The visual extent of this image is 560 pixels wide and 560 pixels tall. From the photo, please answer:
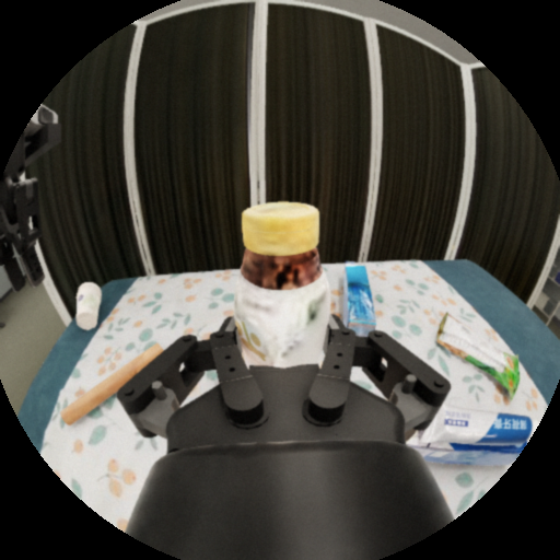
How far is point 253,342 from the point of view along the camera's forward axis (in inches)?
4.40

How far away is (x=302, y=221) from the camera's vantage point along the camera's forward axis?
0.084 metres

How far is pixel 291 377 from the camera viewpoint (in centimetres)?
7.6

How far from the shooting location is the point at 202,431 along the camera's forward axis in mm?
48

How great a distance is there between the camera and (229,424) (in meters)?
0.052

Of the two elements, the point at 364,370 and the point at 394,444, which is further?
the point at 364,370

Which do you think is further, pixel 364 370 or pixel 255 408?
pixel 364 370

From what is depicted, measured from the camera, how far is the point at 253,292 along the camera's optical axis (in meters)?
0.100

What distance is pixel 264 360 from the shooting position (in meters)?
0.116

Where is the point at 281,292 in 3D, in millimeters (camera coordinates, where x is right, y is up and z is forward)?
(1, -6, 96)

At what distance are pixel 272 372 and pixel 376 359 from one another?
0.061 m

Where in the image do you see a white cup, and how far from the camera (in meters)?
(85, 300), 0.304 meters

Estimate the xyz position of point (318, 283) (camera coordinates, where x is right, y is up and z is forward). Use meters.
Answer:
(0.020, -0.002, 0.103)

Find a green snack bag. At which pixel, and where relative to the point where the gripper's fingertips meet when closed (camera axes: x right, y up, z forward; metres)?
(491, 361), offset (0.366, -0.109, 0.044)

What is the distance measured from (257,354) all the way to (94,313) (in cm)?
43.1

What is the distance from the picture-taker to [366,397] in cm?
6.1

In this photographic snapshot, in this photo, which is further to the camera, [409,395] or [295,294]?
[295,294]

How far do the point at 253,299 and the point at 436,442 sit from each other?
23.0 centimetres

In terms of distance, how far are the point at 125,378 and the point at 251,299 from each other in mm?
271
